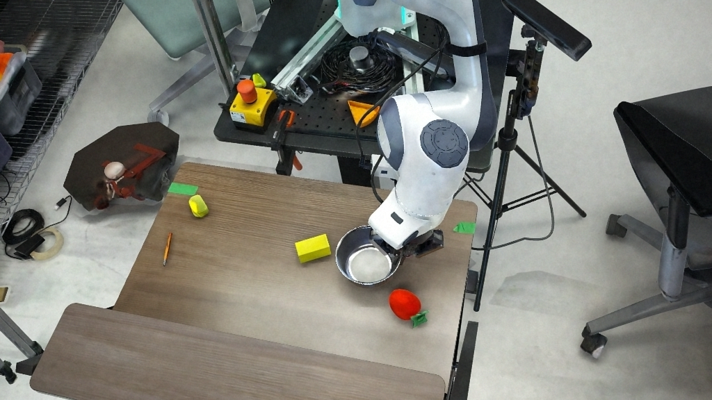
Compare the depth of the chair at (668, 173) and the bar clamp at (287, 164). Which is farther?
bar clamp
Compare the depth of the tomato at (411, 306) and the charger at (33, 244). Which is farther?
charger
Compare the depth of the bag at (140, 155) and the spot at (156, 349). Which is farther?
bag at (140, 155)
Compare the depth of the spot at (185, 82) and the spot at (255, 48). Which is farther?
spot at (185, 82)
Compare the depth of the spot at (399, 0) and the spot at (178, 85). Which is farther?
spot at (178, 85)
Compare the depth of the spot at (672, 37) and the spot at (408, 296). Which is farther?
spot at (672, 37)
Checking: how far is the spot at (672, 37) from the charger at (33, 244) (cm)?
233
I'd like to know the distance between the bag at (140, 155) and the spot at (156, 349). Report lengths in cm.
120
